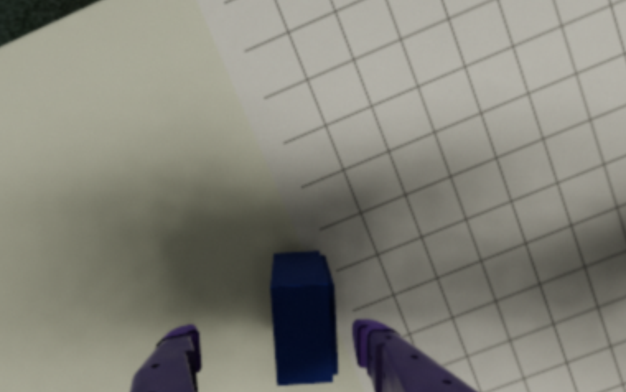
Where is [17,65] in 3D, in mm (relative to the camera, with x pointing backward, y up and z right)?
(-126, 46, -104)

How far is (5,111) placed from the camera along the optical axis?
12.8cm

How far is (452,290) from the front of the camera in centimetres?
14.9

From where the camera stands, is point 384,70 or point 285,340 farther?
point 384,70

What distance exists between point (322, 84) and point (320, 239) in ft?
0.18

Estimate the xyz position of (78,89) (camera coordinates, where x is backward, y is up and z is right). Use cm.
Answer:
(-12.9, 3.8, -8.3)

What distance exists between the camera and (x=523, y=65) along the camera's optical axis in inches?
5.39

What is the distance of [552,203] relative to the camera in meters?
0.15

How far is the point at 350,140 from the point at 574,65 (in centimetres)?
8.2

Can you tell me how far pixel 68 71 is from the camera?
128mm

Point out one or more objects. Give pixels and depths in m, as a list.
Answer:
- blue block (313, 290): 0.111 m

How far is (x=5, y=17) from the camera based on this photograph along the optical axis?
78.1cm

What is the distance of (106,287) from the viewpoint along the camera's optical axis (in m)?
0.14

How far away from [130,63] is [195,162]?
4.1cm

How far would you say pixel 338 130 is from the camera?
137 mm

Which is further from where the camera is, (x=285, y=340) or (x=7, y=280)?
(x=7, y=280)

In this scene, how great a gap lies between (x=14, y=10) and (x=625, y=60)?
105.6 cm
